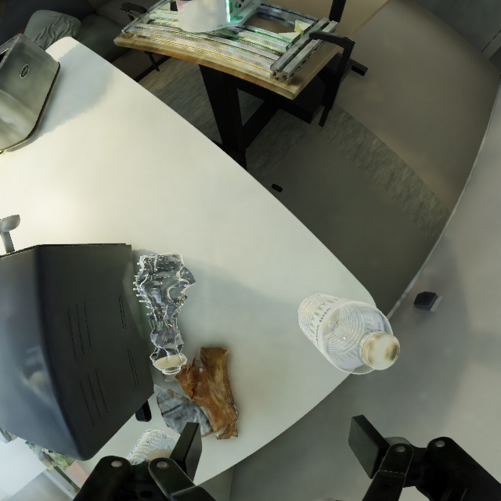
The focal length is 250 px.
[INFO] the crumpled plastic bottle at column 168, row 292 ahead of fingertips along the approach axis (centimeters): 17.3
[INFO] the crumpled snack bag at column 206, row 409 along-axis offset from the fingertips (centimeters): 17.8
[INFO] fingertips → the water bottle at column 336, row 330 (centimeters): 8.8
[INFO] the crumpled plastic bottle at column 168, row 292 L/R of the fingertips: left
[INFO] forward gap from the jaw tips along the approach axis to the spot at pixel column 131, row 463 (centimeters): 12.5
[INFO] the crumpled snack bag at column 206, row 409 horizontal side vs hand: left
[INFO] range to the spot at pixel column 112, row 383 from gripper tips (centimeters): 19.7
[INFO] L/R of the spot at pixel column 198, row 417 w.r.t. gripper: left
